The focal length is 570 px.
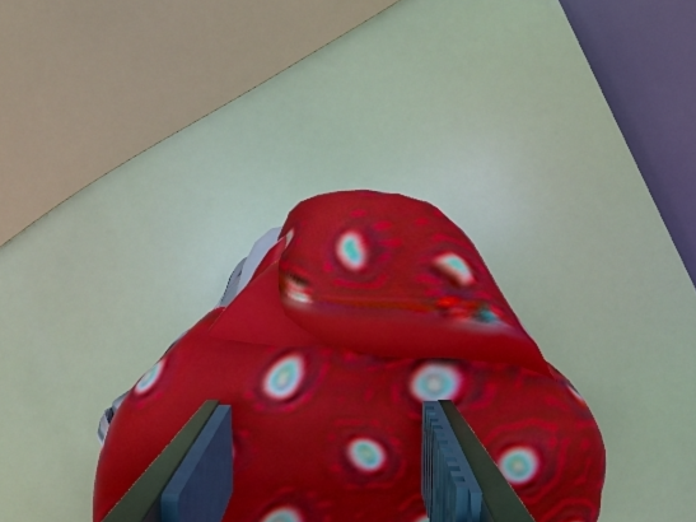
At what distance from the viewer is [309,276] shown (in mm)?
170

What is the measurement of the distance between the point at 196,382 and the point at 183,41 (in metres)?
0.187

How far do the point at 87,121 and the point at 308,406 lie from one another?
0.195 meters

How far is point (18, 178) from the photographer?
0.274 m

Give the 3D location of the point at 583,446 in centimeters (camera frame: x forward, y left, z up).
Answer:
(16.5, -6.8, -5.4)

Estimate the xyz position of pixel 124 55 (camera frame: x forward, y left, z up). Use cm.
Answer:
(27.9, 10.8, 9.9)

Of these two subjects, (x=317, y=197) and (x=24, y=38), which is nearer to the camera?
(x=317, y=197)

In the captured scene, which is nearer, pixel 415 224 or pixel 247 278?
pixel 415 224

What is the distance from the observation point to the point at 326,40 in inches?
11.05

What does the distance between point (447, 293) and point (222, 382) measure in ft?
0.231

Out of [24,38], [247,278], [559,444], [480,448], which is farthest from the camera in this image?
[24,38]

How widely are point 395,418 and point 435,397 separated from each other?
0.52 inches

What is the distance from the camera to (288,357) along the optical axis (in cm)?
17.1

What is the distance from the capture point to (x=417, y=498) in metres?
0.162

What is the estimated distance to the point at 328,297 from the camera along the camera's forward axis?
0.170 metres

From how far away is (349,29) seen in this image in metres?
0.281

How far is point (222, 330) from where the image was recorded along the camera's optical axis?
17.4 cm

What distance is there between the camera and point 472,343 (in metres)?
0.173

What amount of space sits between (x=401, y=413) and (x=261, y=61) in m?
0.191

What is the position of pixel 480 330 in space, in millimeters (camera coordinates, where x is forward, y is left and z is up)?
(171, -40, -21)

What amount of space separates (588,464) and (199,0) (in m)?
0.260

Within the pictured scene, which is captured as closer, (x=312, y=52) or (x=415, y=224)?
(x=415, y=224)

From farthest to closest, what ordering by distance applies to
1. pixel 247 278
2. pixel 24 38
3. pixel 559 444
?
pixel 24 38 → pixel 247 278 → pixel 559 444
